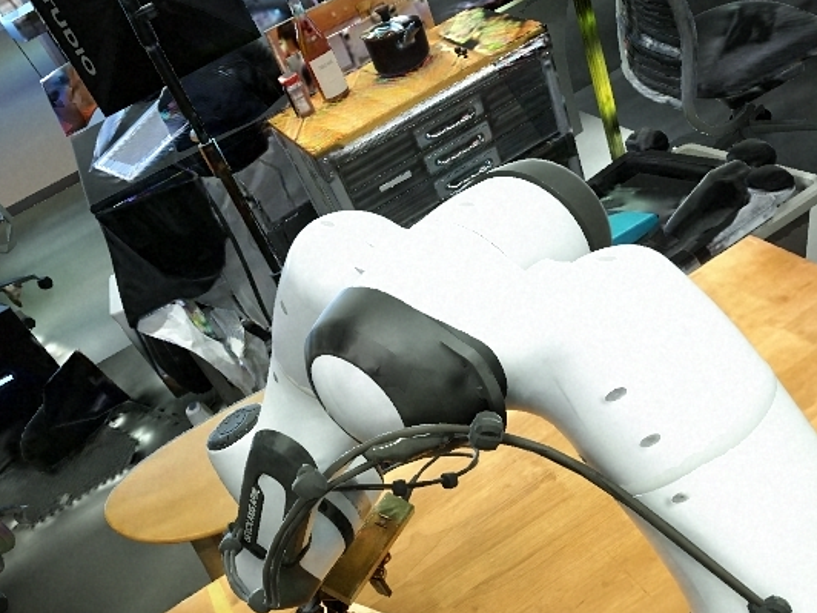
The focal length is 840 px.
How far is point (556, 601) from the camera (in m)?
1.063
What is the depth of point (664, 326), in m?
0.402
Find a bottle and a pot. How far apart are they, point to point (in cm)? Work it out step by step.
Bottle: pixel (329, 80), depth ≈ 220.7 cm
Pot: pixel (386, 56), depth ≈ 219.0 cm
Offset in the image plane ≈ 16.2 cm
Depth offset = 220.7 - 219.0 = 1.7 cm
Straight-line distance = √(offset in the image plane² + depth offset²) = √(16.2² + 1.7²) = 16.3 cm
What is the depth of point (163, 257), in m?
2.345
